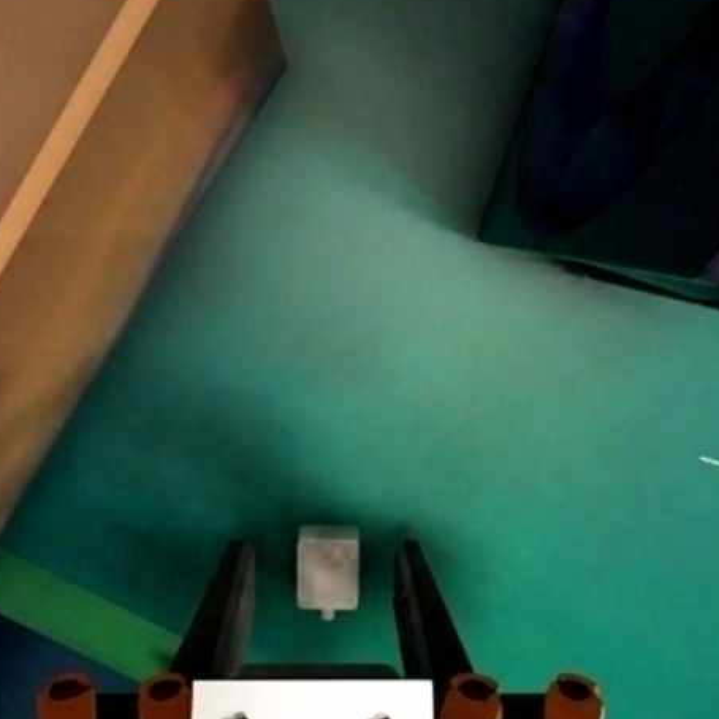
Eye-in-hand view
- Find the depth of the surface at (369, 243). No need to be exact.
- 21 cm
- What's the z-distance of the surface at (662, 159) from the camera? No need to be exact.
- 10 cm
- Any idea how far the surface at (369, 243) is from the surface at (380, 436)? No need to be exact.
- 6 cm
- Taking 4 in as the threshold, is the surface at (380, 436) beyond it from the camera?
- yes
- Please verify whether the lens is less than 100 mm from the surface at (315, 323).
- no
